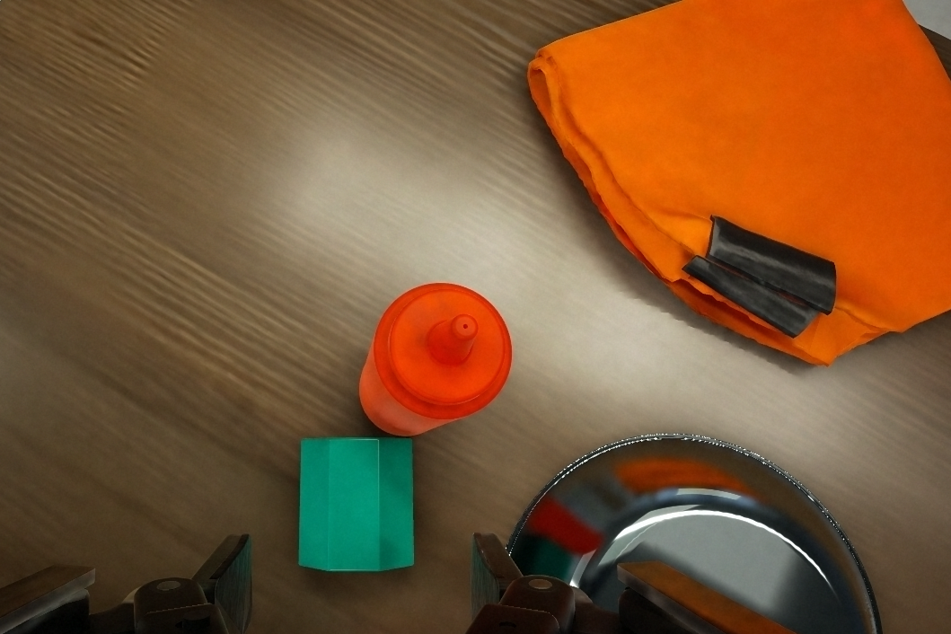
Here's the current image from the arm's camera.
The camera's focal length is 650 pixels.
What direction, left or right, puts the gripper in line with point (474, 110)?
right
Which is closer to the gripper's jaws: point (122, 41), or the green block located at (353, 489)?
green block located at (353, 489)
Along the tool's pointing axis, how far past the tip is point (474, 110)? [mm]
93
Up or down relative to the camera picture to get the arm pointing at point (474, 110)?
up
